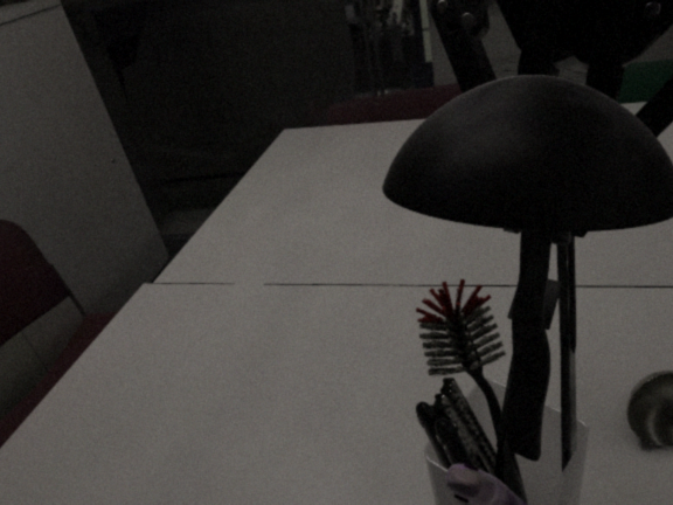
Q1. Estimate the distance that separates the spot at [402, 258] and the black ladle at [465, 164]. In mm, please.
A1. 832 millimeters

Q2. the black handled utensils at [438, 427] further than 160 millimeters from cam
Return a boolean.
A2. true

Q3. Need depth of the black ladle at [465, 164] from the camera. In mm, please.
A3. 148 millimeters

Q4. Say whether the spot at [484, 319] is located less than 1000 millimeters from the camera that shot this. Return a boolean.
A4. true

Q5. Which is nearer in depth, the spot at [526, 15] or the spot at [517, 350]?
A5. the spot at [526, 15]

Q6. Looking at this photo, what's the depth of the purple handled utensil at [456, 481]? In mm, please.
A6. 287 millimeters

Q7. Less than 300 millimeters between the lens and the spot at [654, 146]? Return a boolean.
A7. true

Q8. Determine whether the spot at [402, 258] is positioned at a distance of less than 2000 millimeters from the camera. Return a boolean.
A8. true

